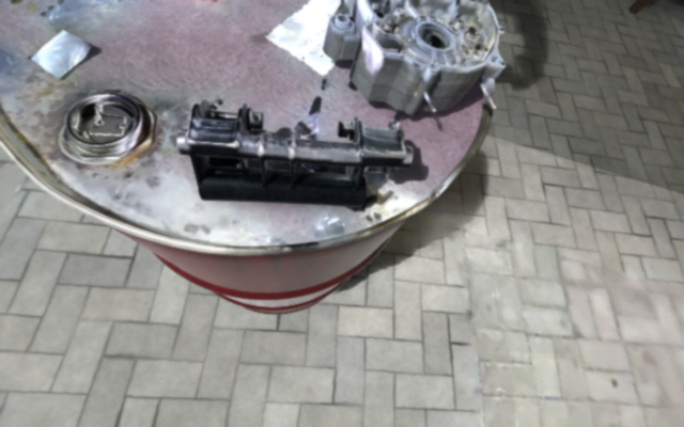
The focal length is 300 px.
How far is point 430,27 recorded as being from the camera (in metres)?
0.341

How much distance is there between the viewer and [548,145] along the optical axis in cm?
157.2

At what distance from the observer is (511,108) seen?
5.366 ft

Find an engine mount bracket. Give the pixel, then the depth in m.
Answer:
(217, 174), 0.259 m

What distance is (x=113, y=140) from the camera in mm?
273

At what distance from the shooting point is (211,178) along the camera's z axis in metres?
0.257

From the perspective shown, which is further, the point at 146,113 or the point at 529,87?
the point at 529,87

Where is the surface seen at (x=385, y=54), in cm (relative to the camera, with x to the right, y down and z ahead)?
(4.1, -14.9, 28.1)

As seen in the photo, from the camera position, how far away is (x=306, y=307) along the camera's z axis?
1.085m

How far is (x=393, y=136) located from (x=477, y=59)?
17.4cm

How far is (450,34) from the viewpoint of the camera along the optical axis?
338 millimetres

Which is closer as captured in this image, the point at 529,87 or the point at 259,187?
the point at 259,187

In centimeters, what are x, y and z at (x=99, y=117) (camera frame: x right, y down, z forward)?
(-23.3, -9.2, 28.9)

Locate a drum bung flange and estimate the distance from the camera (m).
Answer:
[114,151], 0.278 m

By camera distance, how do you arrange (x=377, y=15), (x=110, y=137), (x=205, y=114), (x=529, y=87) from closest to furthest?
(x=205, y=114)
(x=110, y=137)
(x=377, y=15)
(x=529, y=87)

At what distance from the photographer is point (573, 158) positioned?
156.3 cm

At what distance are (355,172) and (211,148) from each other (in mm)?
120

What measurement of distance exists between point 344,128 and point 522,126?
167.9 cm

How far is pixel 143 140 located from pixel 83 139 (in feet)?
0.164
